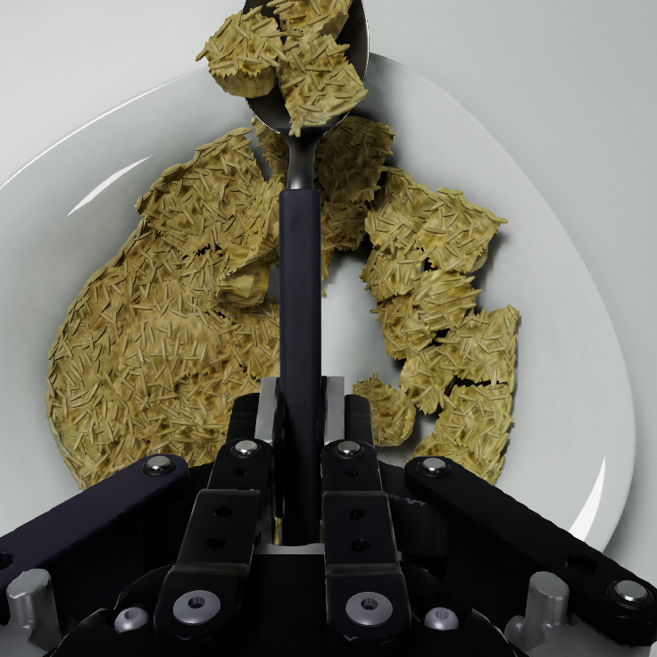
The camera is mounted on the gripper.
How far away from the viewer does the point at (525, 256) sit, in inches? 10.1 in.
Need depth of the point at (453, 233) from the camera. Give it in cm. 25.6 cm.
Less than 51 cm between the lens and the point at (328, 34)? Yep.
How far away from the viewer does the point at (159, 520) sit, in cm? 16.2 cm.
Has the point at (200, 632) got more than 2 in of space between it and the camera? Yep.
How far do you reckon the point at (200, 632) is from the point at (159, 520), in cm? 5.5 cm.
